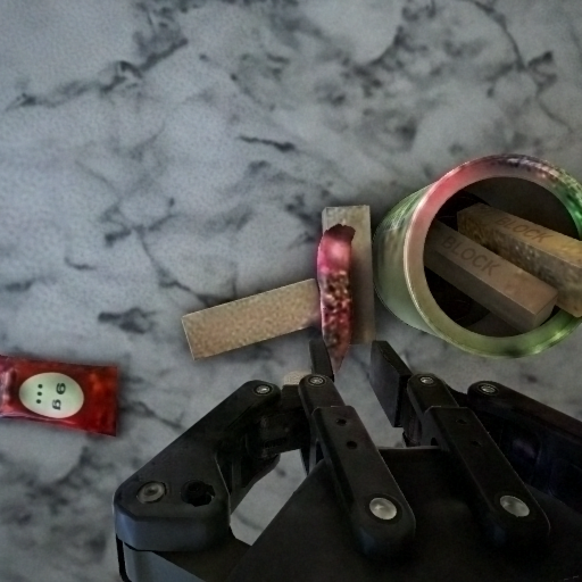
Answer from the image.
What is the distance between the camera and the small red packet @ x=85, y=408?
202 millimetres
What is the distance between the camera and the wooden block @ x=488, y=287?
162 millimetres
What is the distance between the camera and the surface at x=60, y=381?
202 millimetres
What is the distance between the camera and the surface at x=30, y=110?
202 millimetres
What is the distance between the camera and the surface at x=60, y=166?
204 millimetres
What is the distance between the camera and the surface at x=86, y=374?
204 millimetres
